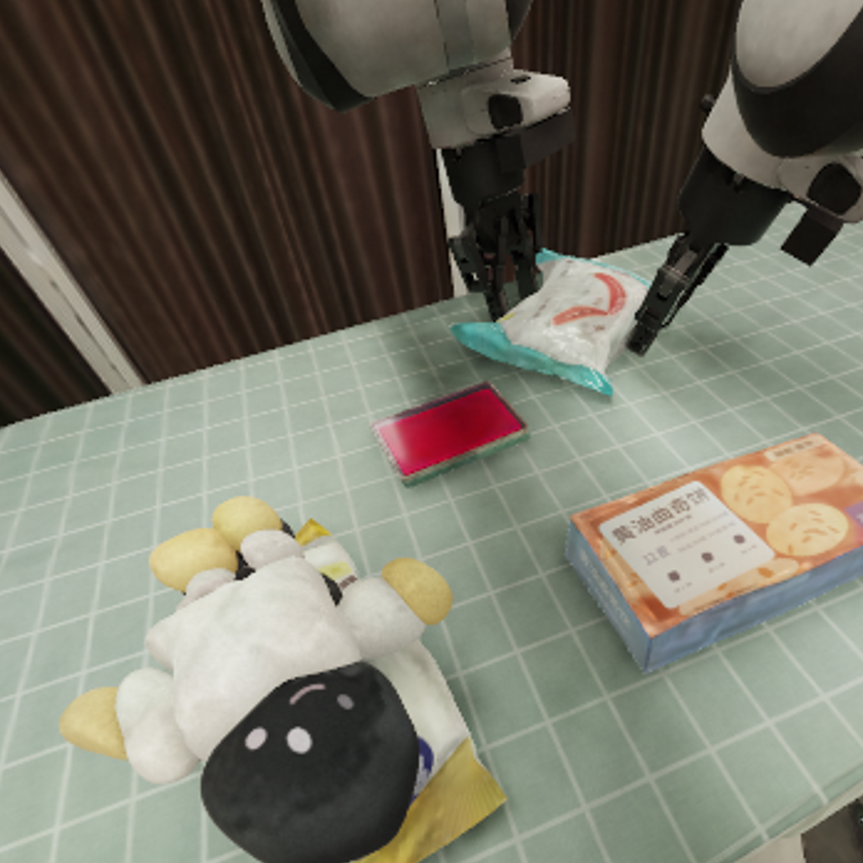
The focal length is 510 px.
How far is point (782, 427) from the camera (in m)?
0.45
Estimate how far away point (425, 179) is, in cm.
69.2
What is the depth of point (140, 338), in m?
0.78
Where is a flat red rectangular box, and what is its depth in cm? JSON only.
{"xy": [467, 437], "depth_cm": 44.4}
